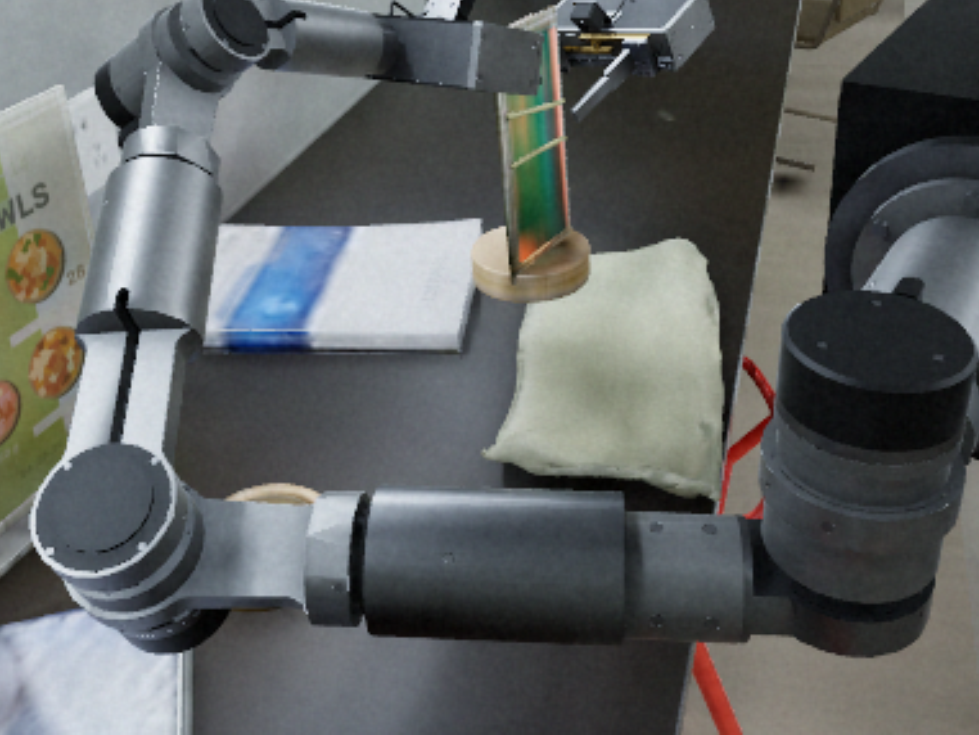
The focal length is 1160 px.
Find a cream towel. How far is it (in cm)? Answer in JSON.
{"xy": [633, 386], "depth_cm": 99.3}
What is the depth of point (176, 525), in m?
0.495
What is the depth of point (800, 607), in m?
0.484
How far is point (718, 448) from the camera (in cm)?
90.3
